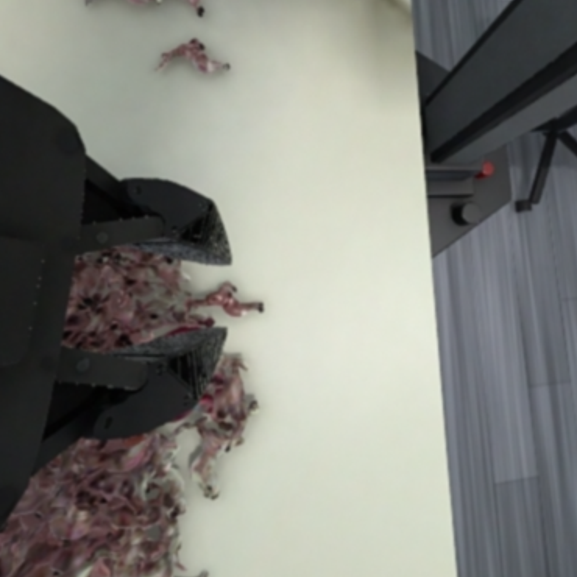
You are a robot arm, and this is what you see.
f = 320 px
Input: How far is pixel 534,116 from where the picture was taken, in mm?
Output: About 352 mm.
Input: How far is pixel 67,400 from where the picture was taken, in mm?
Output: About 109 mm.
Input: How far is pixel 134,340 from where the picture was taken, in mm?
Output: About 251 mm.
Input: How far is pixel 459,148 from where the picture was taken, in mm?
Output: About 491 mm.
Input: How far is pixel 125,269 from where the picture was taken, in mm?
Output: About 235 mm.
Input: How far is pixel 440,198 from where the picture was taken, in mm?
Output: About 690 mm.
